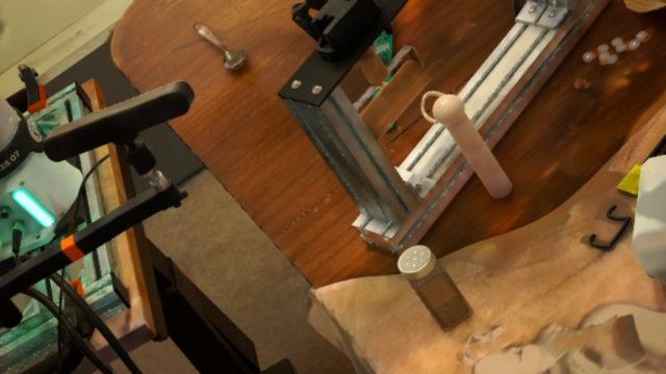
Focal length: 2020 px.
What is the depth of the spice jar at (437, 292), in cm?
252.5
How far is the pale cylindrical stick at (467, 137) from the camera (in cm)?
269.9
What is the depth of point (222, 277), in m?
4.018
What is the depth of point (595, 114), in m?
2.583
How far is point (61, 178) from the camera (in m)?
2.813
